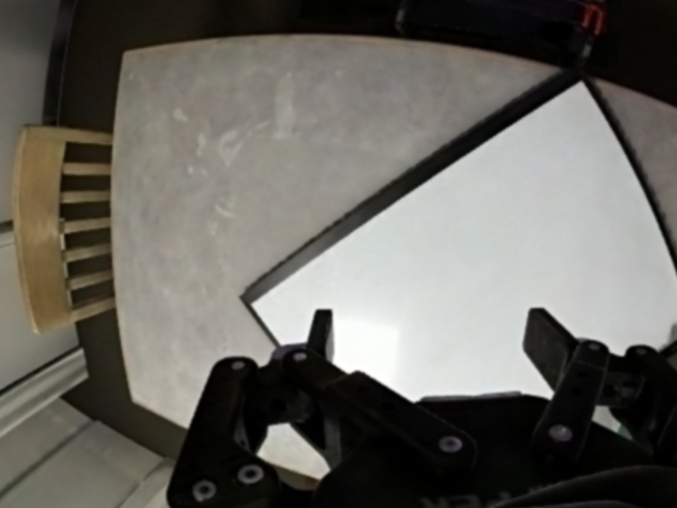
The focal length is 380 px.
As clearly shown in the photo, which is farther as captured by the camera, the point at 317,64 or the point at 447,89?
the point at 317,64

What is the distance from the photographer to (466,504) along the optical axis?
0.190 feet

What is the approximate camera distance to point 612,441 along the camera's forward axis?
6.6 cm

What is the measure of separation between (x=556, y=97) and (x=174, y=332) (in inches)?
28.30

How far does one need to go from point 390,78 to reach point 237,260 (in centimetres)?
34.8

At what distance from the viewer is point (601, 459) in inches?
2.42

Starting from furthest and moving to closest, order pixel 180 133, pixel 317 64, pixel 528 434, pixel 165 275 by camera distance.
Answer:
pixel 165 275 → pixel 180 133 → pixel 317 64 → pixel 528 434

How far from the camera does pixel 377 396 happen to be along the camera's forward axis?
3.32 inches

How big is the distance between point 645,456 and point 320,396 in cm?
8.5

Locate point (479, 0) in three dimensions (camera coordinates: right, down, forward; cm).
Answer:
(17.9, -34.0, 40.0)

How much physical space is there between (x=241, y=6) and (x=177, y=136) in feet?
3.370

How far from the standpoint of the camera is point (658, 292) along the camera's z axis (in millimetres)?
383

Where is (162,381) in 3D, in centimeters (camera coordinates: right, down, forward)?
(-37.3, 26.2, 70.4)

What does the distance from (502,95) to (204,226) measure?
0.474 meters

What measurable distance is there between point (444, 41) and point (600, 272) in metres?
0.973

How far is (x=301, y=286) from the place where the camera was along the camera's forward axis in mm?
538

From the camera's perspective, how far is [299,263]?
1.734 feet

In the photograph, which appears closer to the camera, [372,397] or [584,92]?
[372,397]

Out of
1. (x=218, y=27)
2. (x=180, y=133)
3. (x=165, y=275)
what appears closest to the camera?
(x=180, y=133)

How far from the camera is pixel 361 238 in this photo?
1.623ft

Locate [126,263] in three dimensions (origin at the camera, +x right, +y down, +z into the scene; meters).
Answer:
(-0.413, 0.014, 0.657)

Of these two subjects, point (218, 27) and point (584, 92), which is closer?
point (584, 92)

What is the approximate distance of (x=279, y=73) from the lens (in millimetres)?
489
